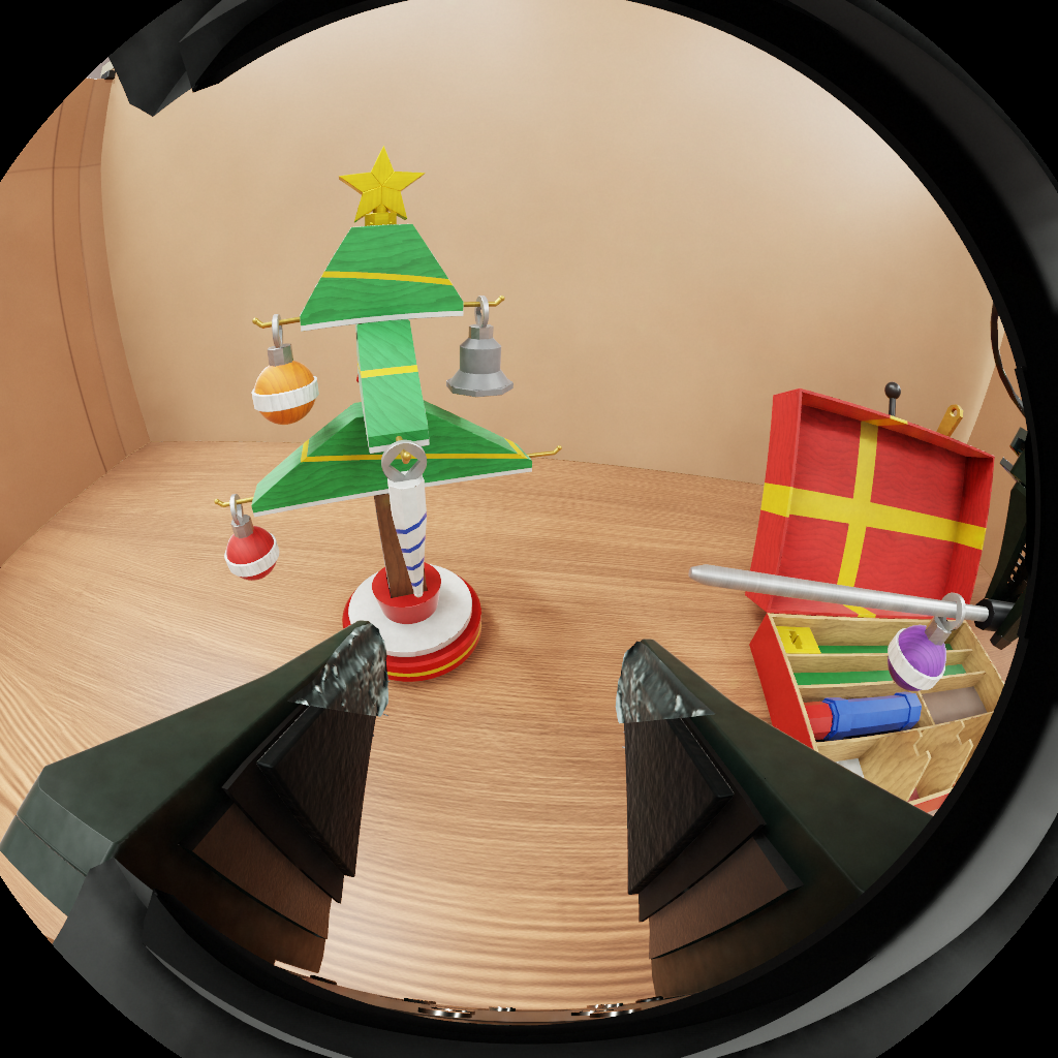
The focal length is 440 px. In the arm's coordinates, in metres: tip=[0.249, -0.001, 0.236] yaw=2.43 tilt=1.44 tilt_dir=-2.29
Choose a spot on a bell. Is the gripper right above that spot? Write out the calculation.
Bell: pixel (469, 382)
Going straight down, the gripper lands at: (498, 845)
Offset right in the picture ≈ -0.030 m
Offset up in the picture ≈ 0.174 m
Picture right, in the arm's axes = (cos(yaw), sin(yaw)) = (cos(2.43), sin(2.43)) = (-0.757, 0.653)
Picture up, in the arm's axes = (-sin(yaw), cos(yaw)) = (-0.653, -0.757)
Move = offset right × picture right + offset up × picture up = -0.030 × (-0.757, 0.653) + 0.174 × (-0.653, -0.757) = (-0.091, -0.151) m
Target = tip + move = (0.249, -0.001) + (-0.091, -0.151) = (0.158, -0.152) m
Length of the move = √((-0.091)² + (-0.151)²) = 0.176 m
Lined up (within 0.02 m)? 0.176 ≥ 0.02, so no
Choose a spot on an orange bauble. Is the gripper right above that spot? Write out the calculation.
Orange bauble: pixel (285, 393)
Going straight down, the gripper lands at: (498, 845)
Offset right in the picture ≈ -0.118 m
Offset up in the picture ≈ 0.129 m
Picture right, in the arm's axes = (cos(yaw), sin(yaw)) = (cos(2.43), sin(2.43)) = (-0.757, 0.653)
Picture up, in the arm's axes = (-sin(yaw), cos(yaw)) = (-0.653, -0.757)
Move = offset right × picture right + offset up × picture up = -0.118 × (-0.757, 0.653) + 0.129 × (-0.653, -0.757) = (0.005, -0.175) m
Target = tip + move = (0.249, -0.001) + (0.005, -0.175) = (0.254, -0.176) m
Length of the move = √(0.005² + (-0.175)²) = 0.175 m
Lined up (within 0.02 m)? 0.175 ≥ 0.02, so no
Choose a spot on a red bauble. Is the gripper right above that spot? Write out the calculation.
Red bauble: pixel (243, 547)
Going straight down, the gripper lands at: (498, 845)
Offset right in the picture ≈ -0.167 m
Offset up in the picture ≈ 0.117 m
Picture right, in the arm's axes = (cos(yaw), sin(yaw)) = (cos(2.43), sin(2.43)) = (-0.757, 0.653)
Picture up, in the arm's axes = (-sin(yaw), cos(yaw)) = (-0.653, -0.757)
Move = offset right × picture right + offset up × picture up = -0.167 × (-0.757, 0.653) + 0.117 × (-0.653, -0.757) = (0.050, -0.198) m
Target = tip + move = (0.249, -0.001) + (0.050, -0.198) = (0.299, -0.199) m
Length of the move = √(0.050² + (-0.198)²) = 0.204 m
Lined up (within 0.02 m)? 0.204 ≥ 0.02, so no
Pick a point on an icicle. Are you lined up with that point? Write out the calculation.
Icicle: pixel (402, 495)
Going straight down, the gripper lands at: (498, 845)
Offset right in the picture ≈ -0.046 m
Offset up in the picture ≈ 0.087 m
Picture right, in the arm's axes = (cos(yaw), sin(yaw)) = (cos(2.43), sin(2.43)) = (-0.757, 0.653)
Picture up, in the arm's axes = (-sin(yaw), cos(yaw)) = (-0.653, -0.757)
Move = offset right × picture right + offset up × picture up = -0.046 × (-0.757, 0.653) + 0.087 × (-0.653, -0.757) = (-0.022, -0.096) m
Target = tip + move = (0.249, -0.001) + (-0.022, -0.096) = (0.227, -0.097) m
Length of the move = √((-0.022)² + (-0.096)²) = 0.098 m
Lined up (within 0.02 m)? 0.098 ≥ 0.02, so no
